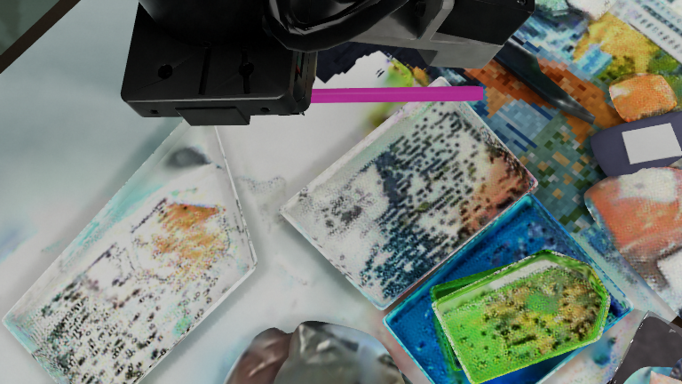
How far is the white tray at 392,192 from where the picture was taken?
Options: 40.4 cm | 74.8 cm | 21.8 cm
40.4 cm
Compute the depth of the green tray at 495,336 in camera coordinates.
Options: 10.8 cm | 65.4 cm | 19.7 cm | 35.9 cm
35.9 cm
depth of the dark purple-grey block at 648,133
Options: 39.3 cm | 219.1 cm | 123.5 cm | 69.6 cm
39.3 cm
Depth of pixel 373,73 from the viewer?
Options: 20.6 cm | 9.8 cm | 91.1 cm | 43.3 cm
43.3 cm
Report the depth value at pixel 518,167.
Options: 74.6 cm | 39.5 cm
39.5 cm
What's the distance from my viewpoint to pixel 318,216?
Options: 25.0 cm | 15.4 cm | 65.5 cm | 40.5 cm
40.5 cm
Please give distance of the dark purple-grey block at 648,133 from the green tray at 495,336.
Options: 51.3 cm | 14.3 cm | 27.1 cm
14.3 cm
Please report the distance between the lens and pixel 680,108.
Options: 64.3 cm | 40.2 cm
40.2 cm
